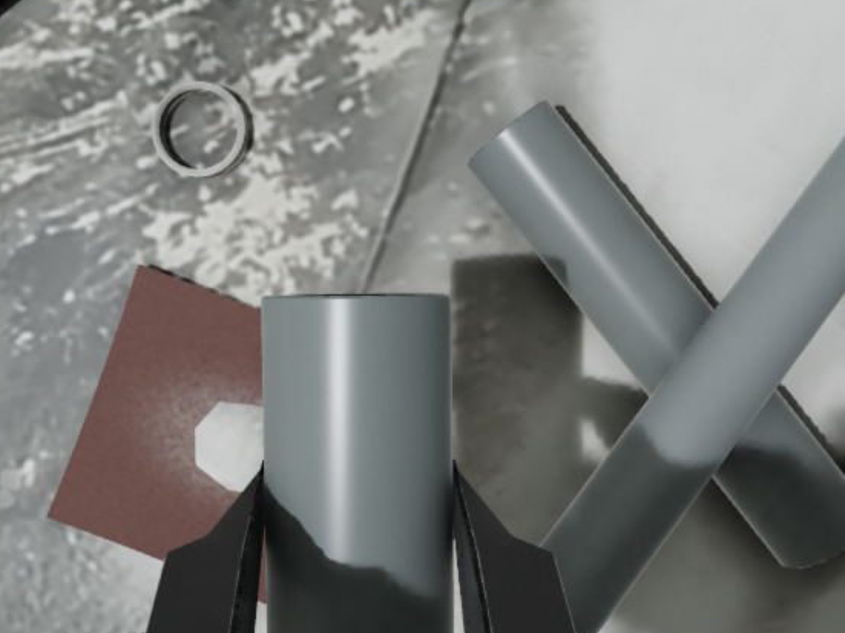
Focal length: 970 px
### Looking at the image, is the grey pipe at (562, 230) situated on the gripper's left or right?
Right

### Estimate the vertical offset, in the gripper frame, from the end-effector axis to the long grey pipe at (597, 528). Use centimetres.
Down 3.5 cm

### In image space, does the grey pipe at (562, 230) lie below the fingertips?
No

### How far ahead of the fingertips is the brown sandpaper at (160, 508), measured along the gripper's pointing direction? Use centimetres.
8.1 cm

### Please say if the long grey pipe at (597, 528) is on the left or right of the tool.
Right

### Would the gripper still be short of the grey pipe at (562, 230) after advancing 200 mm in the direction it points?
No

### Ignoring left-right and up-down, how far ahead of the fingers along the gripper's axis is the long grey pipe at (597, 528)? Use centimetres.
2.7 cm

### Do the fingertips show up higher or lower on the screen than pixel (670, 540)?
Higher

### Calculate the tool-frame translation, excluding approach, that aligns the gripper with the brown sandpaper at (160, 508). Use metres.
Left 0.057 m; down 0.071 m

